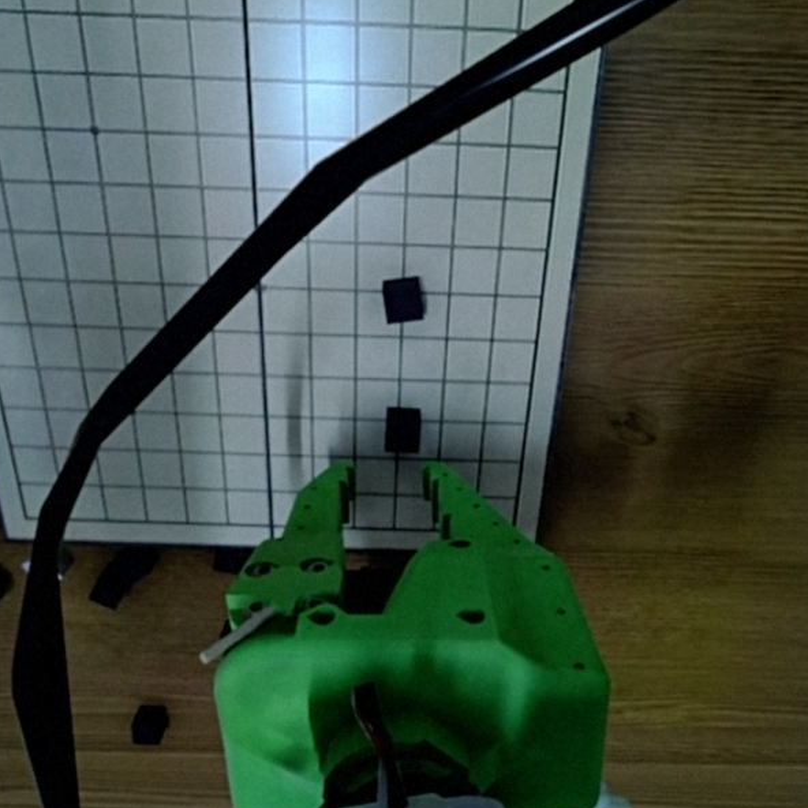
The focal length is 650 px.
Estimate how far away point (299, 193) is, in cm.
5.0
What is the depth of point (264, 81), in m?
0.172
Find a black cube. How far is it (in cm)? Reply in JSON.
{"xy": [406, 418], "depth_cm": 19.9}
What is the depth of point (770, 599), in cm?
25.6
